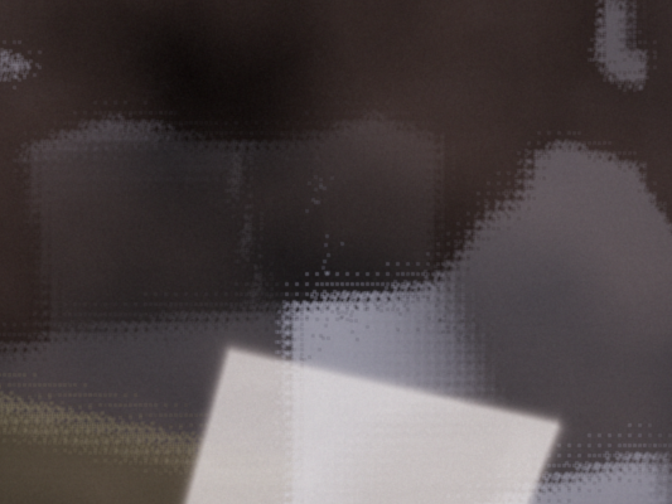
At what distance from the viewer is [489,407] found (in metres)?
0.101

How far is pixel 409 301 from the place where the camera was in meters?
0.097

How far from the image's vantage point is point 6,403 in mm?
99

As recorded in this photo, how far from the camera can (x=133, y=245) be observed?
94 millimetres

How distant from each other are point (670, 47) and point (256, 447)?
41 mm

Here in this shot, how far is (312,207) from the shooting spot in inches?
3.68

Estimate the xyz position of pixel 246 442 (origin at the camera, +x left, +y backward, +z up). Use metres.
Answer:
(0.007, -0.101, -0.014)

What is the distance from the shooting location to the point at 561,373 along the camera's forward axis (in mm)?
100

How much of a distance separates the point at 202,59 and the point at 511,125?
0.83 inches

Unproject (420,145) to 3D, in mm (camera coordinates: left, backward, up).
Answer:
(-6, -92, 7)

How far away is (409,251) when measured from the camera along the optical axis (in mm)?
95

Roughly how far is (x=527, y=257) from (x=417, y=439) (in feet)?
0.054

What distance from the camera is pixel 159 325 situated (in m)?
0.097

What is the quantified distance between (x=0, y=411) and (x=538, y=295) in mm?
40

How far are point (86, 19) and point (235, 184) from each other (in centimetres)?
1.5

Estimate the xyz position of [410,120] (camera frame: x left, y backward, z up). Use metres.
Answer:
(-0.005, -0.091, 0.009)

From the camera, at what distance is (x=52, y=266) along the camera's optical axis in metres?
0.095
